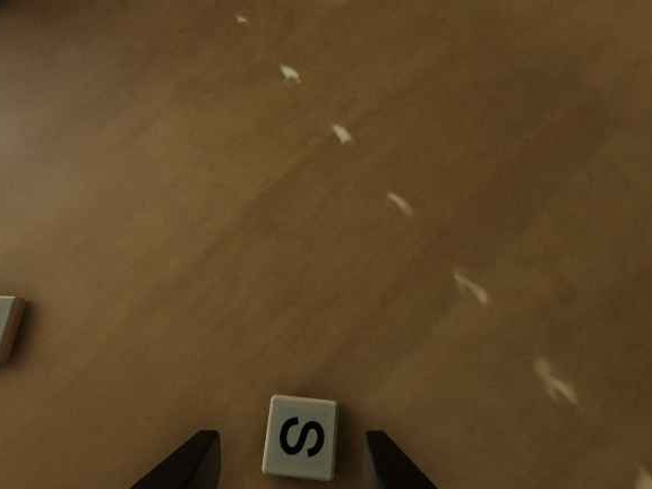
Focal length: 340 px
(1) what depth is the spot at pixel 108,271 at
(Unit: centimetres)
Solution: 10.5 centimetres
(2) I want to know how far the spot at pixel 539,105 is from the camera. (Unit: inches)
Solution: 5.2 inches
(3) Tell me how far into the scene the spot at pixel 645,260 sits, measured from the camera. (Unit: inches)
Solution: 4.5 inches
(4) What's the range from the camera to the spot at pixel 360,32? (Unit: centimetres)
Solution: 14.3 centimetres
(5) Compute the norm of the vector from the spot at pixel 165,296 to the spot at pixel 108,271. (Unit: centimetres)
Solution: 2.1 centimetres
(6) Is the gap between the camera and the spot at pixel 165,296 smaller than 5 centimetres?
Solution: no
